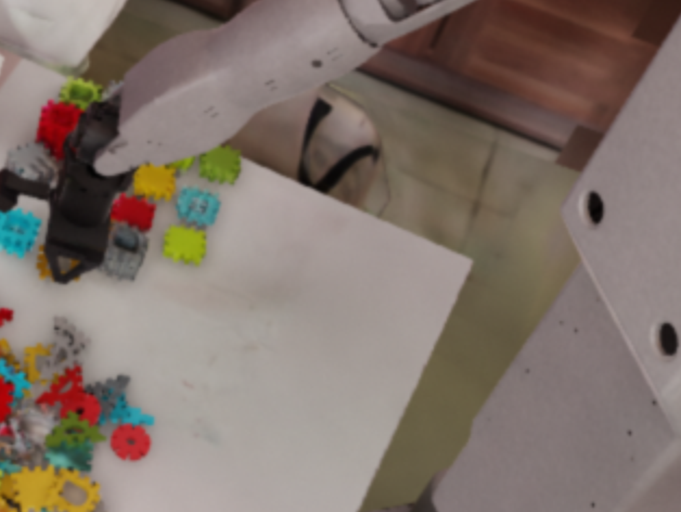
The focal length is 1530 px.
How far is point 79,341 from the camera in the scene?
1.73 metres

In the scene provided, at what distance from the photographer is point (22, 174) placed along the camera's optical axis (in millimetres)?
1826

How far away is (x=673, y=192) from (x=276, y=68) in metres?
0.54

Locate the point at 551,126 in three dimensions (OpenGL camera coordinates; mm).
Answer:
(385, 235, -2795)

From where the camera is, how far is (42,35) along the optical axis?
6.541ft

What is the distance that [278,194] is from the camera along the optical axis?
1970 mm

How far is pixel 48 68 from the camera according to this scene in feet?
6.63

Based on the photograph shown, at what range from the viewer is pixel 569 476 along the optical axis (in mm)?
1319

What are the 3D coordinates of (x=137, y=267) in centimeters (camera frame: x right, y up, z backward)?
(-23.8, -1.4, -179.2)

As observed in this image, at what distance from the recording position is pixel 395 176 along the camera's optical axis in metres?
2.71

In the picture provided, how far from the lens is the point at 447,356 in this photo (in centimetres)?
249.7

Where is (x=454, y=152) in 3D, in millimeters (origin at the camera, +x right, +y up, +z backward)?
(208, 188, -2797)

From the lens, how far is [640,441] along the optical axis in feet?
4.01
